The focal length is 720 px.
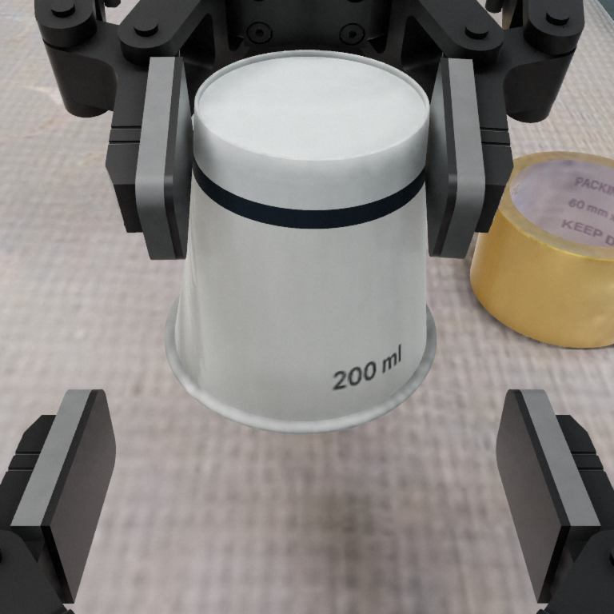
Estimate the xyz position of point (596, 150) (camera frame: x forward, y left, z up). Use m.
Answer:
(0.503, -0.203, 0.109)

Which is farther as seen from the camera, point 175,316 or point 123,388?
point 123,388

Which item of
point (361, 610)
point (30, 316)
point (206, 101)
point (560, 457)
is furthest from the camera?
point (30, 316)

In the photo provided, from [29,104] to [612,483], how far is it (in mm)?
462

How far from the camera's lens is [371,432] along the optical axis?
316mm

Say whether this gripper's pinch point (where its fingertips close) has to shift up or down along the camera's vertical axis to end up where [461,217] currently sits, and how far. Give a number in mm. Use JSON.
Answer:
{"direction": "up", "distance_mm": 38}

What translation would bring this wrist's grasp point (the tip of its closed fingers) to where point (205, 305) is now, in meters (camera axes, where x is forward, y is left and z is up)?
(0.013, 0.024, 0.022)

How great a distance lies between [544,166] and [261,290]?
0.270 meters

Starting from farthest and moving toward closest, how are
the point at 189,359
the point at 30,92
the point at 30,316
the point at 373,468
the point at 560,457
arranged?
1. the point at 30,92
2. the point at 30,316
3. the point at 373,468
4. the point at 189,359
5. the point at 560,457

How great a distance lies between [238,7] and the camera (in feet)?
0.567

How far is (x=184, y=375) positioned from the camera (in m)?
0.191

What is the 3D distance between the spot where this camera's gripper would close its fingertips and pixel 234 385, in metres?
0.026

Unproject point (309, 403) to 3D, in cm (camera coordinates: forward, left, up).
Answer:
(17.8, -0.1, -2.4)

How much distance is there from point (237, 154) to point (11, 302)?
268 millimetres

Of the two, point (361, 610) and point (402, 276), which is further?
point (361, 610)

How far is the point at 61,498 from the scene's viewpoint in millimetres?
125

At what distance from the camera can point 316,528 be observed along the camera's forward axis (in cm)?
28.1

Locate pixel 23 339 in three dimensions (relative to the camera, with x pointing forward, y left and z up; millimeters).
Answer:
(352, 139, -16)

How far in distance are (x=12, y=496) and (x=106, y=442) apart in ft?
0.087

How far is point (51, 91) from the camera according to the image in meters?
0.546

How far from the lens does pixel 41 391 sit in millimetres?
328

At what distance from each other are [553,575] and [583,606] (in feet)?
0.070

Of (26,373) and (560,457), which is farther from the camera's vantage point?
(26,373)

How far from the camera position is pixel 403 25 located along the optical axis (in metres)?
0.167

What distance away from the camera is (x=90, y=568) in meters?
0.266

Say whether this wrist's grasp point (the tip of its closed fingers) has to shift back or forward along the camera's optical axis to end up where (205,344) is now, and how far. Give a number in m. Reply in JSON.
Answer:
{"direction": "forward", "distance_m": 0.019}
